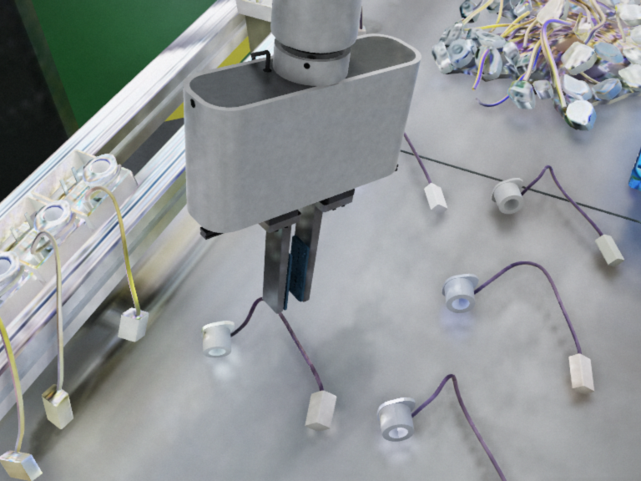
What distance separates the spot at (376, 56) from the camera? 49.8 cm
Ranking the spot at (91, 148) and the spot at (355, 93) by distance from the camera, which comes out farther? The spot at (91, 148)
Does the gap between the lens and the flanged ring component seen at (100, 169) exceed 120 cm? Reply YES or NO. NO
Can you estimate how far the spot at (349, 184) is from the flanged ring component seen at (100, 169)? 17.9 cm
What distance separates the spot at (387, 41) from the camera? 51.8 cm
